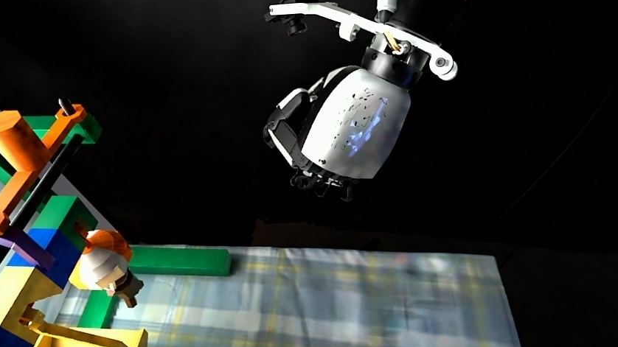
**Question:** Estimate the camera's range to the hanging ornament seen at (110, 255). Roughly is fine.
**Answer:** 27 cm

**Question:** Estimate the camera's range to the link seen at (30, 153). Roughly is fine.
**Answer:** 21 cm

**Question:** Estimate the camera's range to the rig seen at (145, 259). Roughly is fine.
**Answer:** 44 cm

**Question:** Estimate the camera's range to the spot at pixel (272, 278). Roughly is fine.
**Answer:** 44 cm

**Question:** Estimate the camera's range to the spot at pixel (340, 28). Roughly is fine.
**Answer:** 32 cm

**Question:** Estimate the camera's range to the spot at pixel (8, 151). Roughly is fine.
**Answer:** 20 cm

